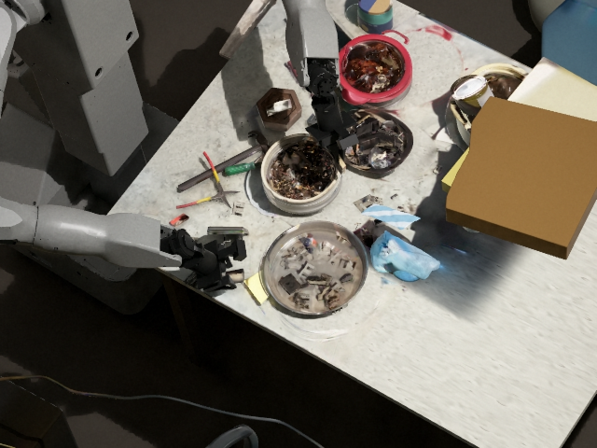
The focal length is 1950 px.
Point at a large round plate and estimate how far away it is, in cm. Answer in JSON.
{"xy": [337, 248], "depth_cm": 454.9}
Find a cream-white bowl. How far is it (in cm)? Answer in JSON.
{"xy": [270, 155], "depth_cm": 462.1}
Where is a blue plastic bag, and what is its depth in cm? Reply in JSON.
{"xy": [386, 259], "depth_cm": 448.5}
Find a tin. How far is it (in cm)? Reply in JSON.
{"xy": [465, 95], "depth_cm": 457.3}
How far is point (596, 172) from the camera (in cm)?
434.9
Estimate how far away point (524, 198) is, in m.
4.33
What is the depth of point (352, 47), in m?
4.75
